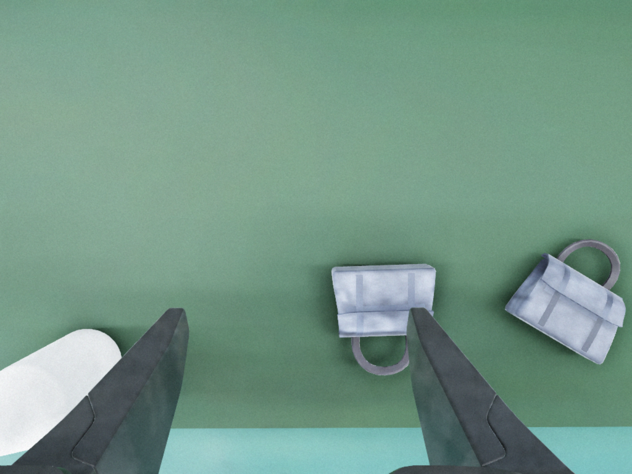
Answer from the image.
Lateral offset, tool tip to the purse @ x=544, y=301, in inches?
Looks like 4.2in right.
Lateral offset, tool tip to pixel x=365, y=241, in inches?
Looks like 1.1in right.
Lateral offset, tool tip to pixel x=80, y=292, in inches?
Looks like 4.2in left.
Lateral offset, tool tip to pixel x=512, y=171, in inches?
Looks like 3.9in right.
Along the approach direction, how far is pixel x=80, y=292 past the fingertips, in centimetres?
7.9cm forward.
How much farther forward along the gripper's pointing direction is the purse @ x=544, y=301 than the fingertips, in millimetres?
The purse @ x=544, y=301: 66mm.
